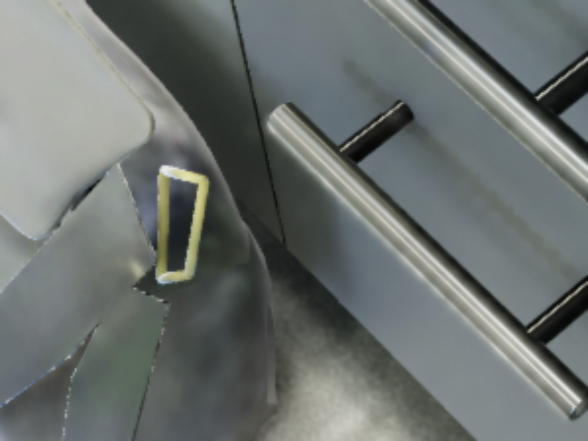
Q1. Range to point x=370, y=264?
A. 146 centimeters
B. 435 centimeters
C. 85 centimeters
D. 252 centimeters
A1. C.

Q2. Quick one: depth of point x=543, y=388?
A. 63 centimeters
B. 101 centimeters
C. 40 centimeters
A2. A.

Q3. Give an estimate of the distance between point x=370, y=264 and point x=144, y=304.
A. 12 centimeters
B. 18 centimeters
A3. A.

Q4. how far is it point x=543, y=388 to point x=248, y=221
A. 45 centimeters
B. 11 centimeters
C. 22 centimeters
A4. A.

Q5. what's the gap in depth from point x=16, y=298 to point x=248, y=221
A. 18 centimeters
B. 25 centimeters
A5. B.

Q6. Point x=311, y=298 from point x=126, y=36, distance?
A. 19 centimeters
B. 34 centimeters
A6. A.

